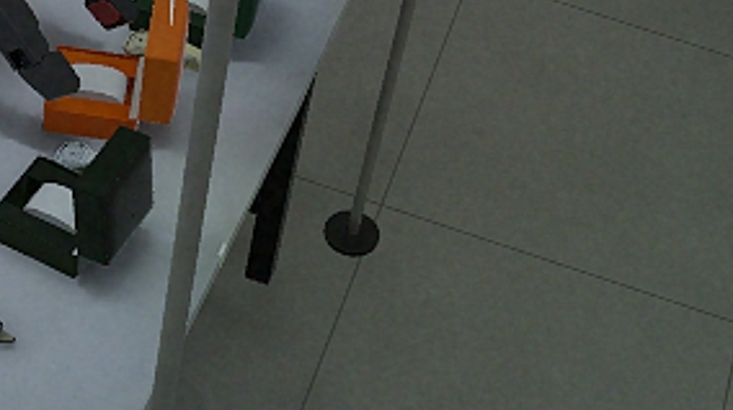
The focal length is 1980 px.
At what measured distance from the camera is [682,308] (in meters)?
3.152

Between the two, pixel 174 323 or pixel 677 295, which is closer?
pixel 174 323

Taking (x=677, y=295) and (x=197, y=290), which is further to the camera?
(x=677, y=295)

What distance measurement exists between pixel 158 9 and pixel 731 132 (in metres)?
1.550

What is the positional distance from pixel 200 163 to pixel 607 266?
188.7 cm

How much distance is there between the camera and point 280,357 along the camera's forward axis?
116.52 inches

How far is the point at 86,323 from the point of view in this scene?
2.027m

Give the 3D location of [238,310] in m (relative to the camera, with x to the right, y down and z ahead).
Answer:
(-0.194, 0.161, 3.003)

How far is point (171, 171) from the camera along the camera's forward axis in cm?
217.9

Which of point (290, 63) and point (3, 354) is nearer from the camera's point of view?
point (3, 354)

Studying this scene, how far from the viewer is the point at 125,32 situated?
230.7 centimetres

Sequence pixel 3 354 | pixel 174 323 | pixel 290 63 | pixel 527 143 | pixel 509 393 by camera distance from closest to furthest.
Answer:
pixel 174 323 → pixel 3 354 → pixel 290 63 → pixel 509 393 → pixel 527 143

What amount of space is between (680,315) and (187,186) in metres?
1.867

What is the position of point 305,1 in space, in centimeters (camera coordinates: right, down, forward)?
(-7.3, -24.7, 239.0)

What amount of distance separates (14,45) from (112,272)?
0.852 ft

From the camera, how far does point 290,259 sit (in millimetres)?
3085

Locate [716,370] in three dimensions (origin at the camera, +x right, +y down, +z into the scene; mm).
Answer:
(541, 255, 3082)

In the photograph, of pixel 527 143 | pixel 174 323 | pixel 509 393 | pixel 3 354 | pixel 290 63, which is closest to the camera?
pixel 174 323

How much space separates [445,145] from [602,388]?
1.703 feet

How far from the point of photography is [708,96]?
3.477 metres

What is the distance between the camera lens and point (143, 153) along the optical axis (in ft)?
6.558

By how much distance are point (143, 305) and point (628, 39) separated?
5.542ft

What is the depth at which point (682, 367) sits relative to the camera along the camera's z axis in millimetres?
3074
